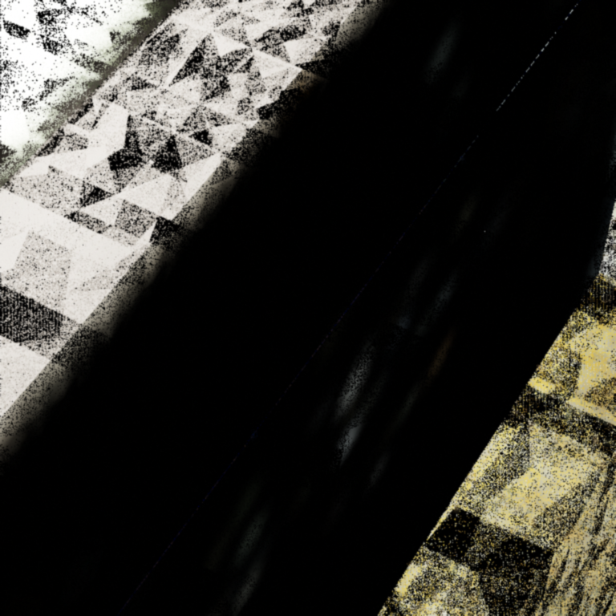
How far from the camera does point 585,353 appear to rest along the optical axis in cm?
545.3

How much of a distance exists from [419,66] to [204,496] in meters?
0.82

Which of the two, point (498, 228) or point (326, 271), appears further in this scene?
point (498, 228)

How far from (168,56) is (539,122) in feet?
6.47

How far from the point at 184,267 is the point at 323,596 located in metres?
1.70

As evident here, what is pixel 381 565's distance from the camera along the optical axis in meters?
4.70

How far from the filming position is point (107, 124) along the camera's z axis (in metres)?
2.36

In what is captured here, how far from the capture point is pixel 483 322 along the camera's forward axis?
15.085 feet

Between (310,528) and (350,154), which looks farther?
(310,528)

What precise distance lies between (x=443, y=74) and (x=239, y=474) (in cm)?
80.5

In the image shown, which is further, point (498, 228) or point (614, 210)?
point (614, 210)

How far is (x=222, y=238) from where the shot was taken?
112.96 inches

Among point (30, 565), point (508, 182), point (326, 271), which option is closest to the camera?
point (30, 565)

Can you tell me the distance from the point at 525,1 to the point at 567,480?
176.3 cm

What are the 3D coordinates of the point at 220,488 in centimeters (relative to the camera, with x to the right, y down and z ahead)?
(-15.0, 31.1, 335.2)

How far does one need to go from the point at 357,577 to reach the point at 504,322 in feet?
2.45

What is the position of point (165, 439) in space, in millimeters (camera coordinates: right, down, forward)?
(-220, 202, 3006)

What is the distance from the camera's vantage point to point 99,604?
3051 mm

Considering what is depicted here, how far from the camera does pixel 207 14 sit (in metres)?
2.48

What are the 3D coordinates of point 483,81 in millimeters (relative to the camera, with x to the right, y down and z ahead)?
(337, -436, 3751)

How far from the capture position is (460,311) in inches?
171.48

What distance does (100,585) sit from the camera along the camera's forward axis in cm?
301.8

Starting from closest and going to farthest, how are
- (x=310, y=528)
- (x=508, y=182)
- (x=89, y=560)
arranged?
(x=89, y=560)
(x=310, y=528)
(x=508, y=182)
